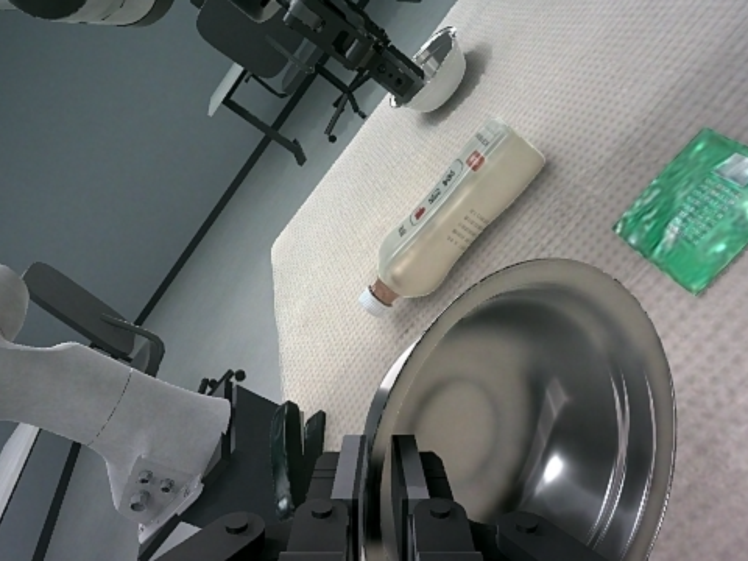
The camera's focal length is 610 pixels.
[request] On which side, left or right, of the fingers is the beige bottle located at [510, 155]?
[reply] right
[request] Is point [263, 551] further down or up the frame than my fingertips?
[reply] down
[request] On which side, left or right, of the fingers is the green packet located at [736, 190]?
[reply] right
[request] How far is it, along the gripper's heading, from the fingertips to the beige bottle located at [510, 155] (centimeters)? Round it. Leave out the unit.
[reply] 38
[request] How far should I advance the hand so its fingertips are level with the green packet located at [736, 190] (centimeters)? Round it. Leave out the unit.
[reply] 20
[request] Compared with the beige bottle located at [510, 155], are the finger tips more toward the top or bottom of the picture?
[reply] bottom
